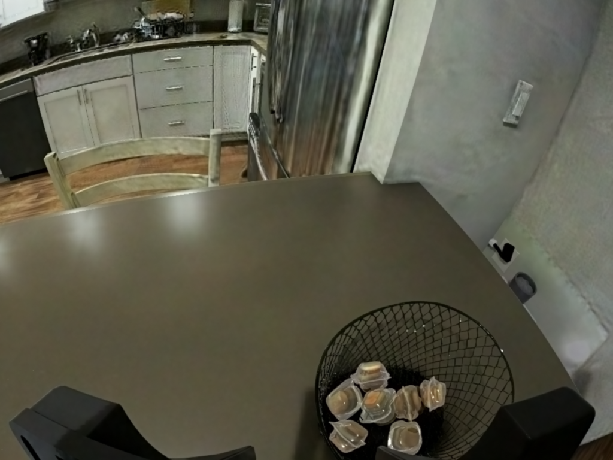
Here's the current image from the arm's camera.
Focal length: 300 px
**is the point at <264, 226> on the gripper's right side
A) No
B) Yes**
A) No

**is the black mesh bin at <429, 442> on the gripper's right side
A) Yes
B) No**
A) Yes

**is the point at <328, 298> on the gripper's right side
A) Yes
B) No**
A) Yes

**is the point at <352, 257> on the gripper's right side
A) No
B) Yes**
B) Yes

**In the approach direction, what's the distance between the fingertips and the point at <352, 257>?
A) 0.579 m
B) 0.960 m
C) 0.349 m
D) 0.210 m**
C) 0.349 m

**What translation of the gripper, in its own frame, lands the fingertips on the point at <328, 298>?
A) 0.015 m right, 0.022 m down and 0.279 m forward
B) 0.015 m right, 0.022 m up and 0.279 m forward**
A) 0.015 m right, 0.022 m down and 0.279 m forward

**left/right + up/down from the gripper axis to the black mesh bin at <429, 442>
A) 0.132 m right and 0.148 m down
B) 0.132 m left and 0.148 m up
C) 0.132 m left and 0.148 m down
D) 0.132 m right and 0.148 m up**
A) 0.132 m right and 0.148 m down

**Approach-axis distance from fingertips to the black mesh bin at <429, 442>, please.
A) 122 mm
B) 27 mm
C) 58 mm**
A) 122 mm

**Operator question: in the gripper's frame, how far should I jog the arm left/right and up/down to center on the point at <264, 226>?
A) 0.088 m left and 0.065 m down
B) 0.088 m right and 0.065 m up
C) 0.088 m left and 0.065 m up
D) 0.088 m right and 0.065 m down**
C) 0.088 m left and 0.065 m up

